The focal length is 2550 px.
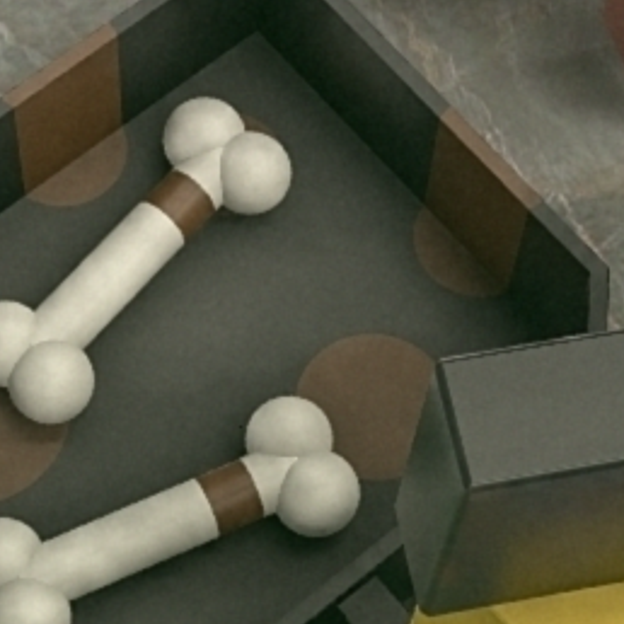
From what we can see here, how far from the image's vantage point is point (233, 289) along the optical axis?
42.8cm

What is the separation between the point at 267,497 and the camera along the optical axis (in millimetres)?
402

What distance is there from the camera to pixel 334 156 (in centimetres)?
44.0

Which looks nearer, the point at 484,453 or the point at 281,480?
the point at 484,453

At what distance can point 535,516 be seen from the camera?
0.249 m

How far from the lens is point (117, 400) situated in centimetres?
41.9

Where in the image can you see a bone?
[214,156]

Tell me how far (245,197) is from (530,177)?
4.16 inches

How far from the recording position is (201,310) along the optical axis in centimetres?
42.7

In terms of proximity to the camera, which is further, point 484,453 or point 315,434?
point 315,434

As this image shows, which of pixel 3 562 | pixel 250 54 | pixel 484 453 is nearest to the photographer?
pixel 484 453

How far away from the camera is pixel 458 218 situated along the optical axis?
0.428 m

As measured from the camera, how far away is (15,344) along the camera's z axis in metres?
0.408

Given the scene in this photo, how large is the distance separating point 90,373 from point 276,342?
0.033 meters

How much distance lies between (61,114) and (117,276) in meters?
0.029

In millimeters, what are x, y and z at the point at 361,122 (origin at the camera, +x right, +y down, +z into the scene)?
(8, -32, 436)

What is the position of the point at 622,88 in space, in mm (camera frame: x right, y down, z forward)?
(64, -46, 523)

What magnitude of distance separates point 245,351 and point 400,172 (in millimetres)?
42
